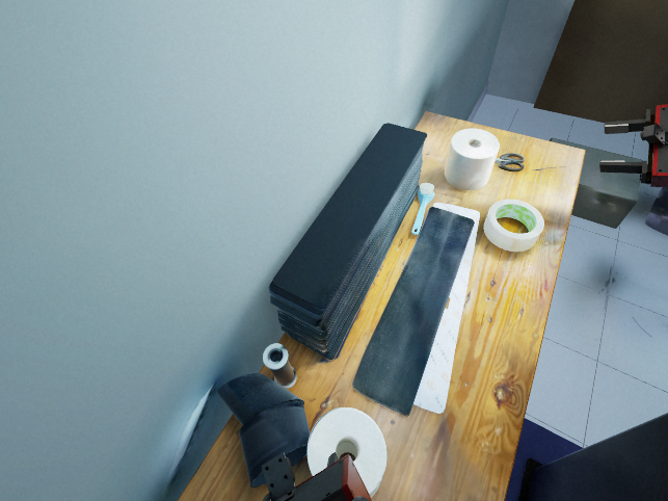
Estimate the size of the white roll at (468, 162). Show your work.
Physical size: about 14.3 cm
Opposite edges: (460, 189), (479, 129)
Size in pixels = sqrt((479 - 460)^2 + (189 - 129)^2) = 63 px
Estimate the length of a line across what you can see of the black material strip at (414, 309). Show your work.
Physical size: about 10.1 cm
Opposite edges: (388, 300), (441, 318)
Size in pixels = sqrt((441 - 388)^2 + (318 - 300)^2) = 56 px
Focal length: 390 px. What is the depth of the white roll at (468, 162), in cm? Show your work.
Distance = focal length * physical size / size in pixels = 390 * 14.3 / 63 = 88.5 cm
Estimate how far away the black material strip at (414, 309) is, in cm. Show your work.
Distance = focal length * physical size / size in pixels = 390 * 10.1 / 56 = 70.3 cm
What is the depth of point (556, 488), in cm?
96.9
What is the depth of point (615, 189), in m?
1.655
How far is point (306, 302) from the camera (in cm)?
60.2
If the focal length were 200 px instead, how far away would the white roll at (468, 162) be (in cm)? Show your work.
Distance = focal length * physical size / size in pixels = 200 * 14.3 / 63 = 45.4 cm
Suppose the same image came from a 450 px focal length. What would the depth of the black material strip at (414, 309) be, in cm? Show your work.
Distance = focal length * physical size / size in pixels = 450 * 10.1 / 56 = 81.2 cm
